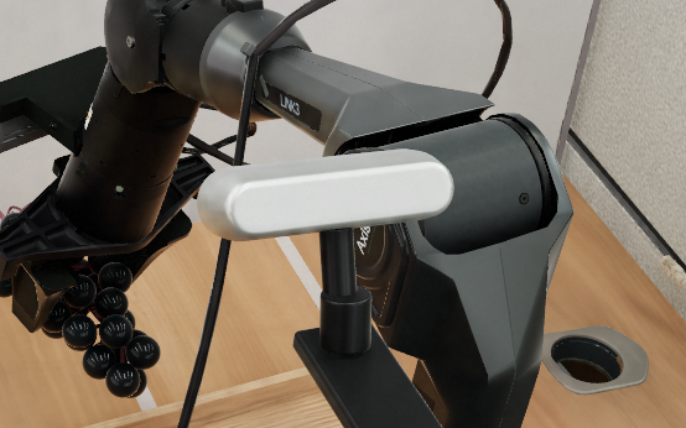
Operator: Can you tell how far the spot at pixel (161, 314) is from the camera? Give it in metres.
Robot: 1.46 metres
Operator: Between the spot at pixel (460, 400) and the spot at pixel (161, 314), what's the distance? Give it in metres.
Robot: 0.59 metres
Operator: Is the spot at pixel (550, 161) less than 0.48 metres out from the lens?
Robot: No
Operator: Can you tell how far the spot at pixel (661, 31) is from the camera? Give it in metres.
Robot: 1.53 metres
Operator: Looking at this photo, what's the depth of the spot at pixel (582, 134)? Give it in metres.
Robot: 1.66 metres
